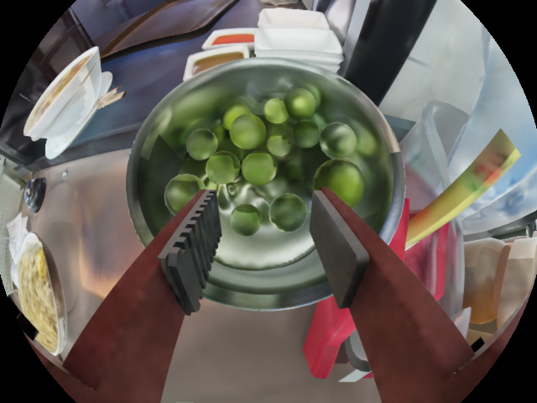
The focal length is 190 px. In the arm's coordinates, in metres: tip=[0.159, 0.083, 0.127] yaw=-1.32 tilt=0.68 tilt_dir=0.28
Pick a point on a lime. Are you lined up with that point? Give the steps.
Lime: pixel (254, 165)
Spot straight below the gripper: (267, 228)
Gap right in the picture ≈ -0.007 m
Gap up in the picture ≈ 0.038 m
Picture right, in the arm's axes = (cos(yaw), sin(yaw)) = (cos(-1.32), sin(-1.32)) = (0.248, -0.969)
Picture up, in the arm's axes = (-sin(yaw), cos(yaw)) = (0.969, 0.248)
Move = gap right × picture right + gap up × picture up = -0.007 × (0.248, -0.969) + 0.038 × (0.969, 0.248) = (0.035, 0.016) m
New position = tip + move = (0.159, 0.083) + (0.035, 0.016) = (0.194, 0.099) m
Distance to move = √(0.035² + 0.016²) = 0.038 m
Lined up (within 0.02 m)? 0.038 ≥ 0.02, so no
